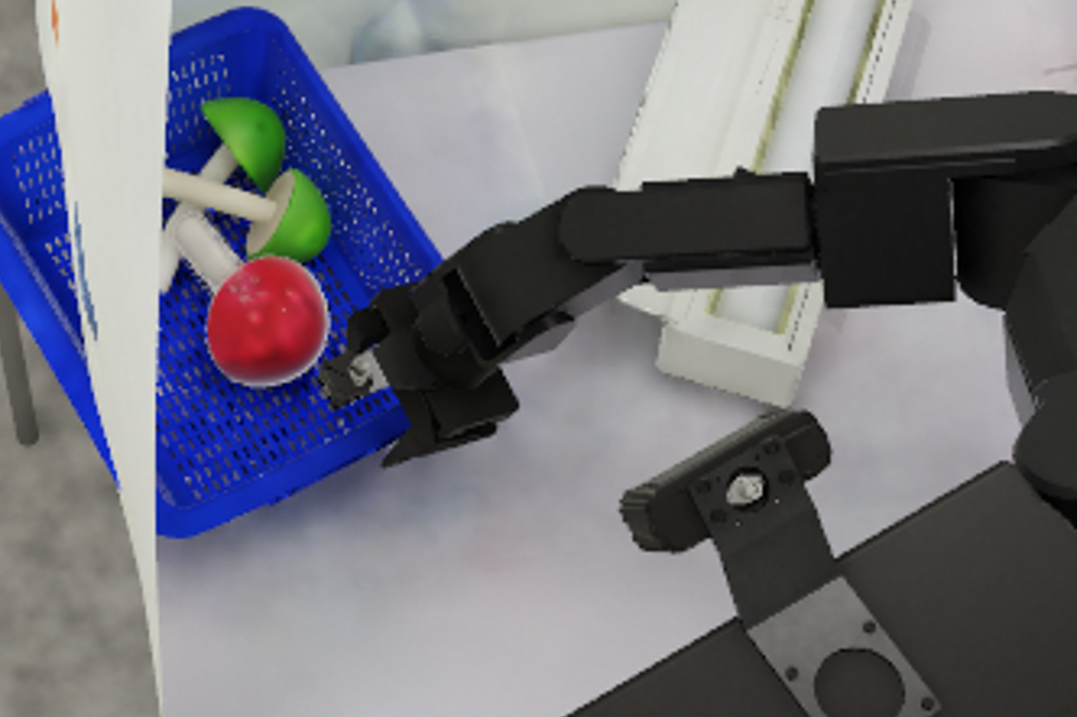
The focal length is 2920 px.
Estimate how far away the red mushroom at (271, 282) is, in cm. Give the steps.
Physical size ≈ 7.3 cm
Edge pixels: (207, 306), (307, 270)
Size in the image = √((307 - 207)² + (306 - 270)²) = 106 px
Distance from the camera = focal length × physical size / size in the image = 2920 × 7.3 / 106 = 201.1 cm
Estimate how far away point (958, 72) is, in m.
2.16
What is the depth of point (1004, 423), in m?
2.01
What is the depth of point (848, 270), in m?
1.72
